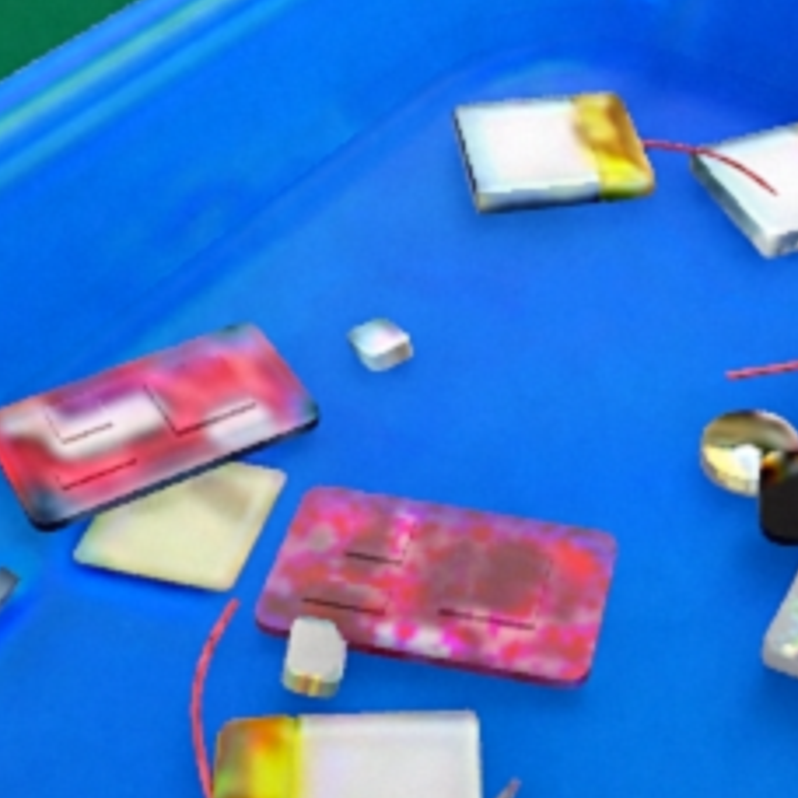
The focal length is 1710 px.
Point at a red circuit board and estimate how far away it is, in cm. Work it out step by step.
Pixel: (341, 551)
Opposite edges: (276, 554), (601, 613)
Apparent size = √((601 − 276)² + (613 − 554)²) = 330 px
Real size ≈ 2.8 cm
Depth = focal length × real size ÷ apparent size = 1710 × 2.8 ÷ 330 = 14.5 cm
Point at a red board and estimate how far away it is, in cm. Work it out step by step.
Pixel: (197, 432)
Opposite edges: (7, 478), (288, 367)
Apparent size = √((288 − 7)² + (478 − 367)²) = 302 px
Real size ≈ 2.8 cm
Depth = focal length × real size ÷ apparent size = 1710 × 2.8 ÷ 302 = 15.9 cm
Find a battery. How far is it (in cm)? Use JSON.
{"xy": [313, 785], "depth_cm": 12.8}
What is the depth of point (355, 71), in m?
0.200
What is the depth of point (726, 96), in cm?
20.7
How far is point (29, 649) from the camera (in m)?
0.143
